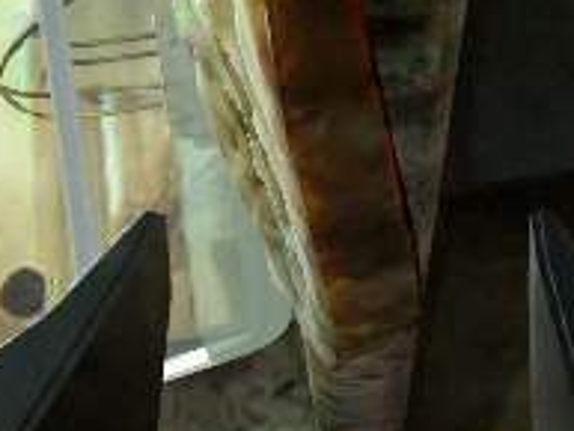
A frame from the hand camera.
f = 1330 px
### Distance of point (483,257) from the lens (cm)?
36.5

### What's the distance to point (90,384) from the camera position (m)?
0.143

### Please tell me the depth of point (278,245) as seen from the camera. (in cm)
17.7

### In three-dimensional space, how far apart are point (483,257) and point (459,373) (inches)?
5.5

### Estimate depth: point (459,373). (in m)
0.495

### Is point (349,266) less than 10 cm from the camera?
no

